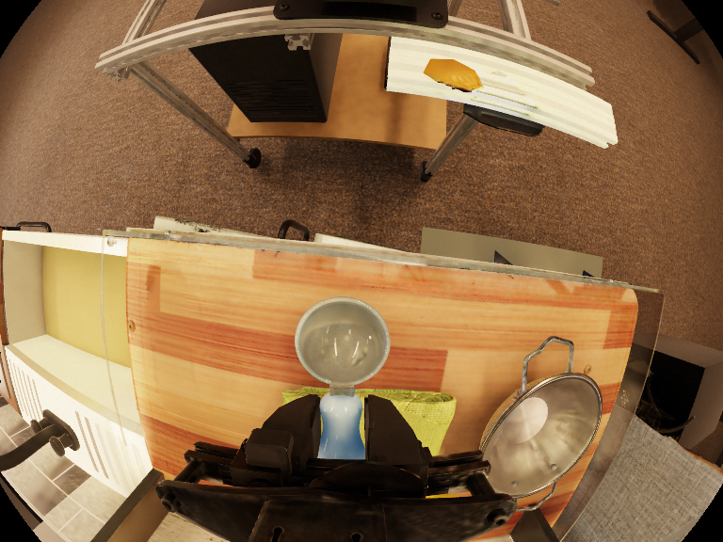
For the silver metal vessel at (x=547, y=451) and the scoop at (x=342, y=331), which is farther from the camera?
the silver metal vessel
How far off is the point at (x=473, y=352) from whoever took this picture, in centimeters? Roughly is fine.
16 centimeters
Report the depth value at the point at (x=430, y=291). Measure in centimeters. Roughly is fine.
16 centimeters
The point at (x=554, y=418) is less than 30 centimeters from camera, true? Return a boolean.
true
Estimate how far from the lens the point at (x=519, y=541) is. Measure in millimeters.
150 millimeters
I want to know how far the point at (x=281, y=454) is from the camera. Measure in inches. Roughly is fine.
3 inches
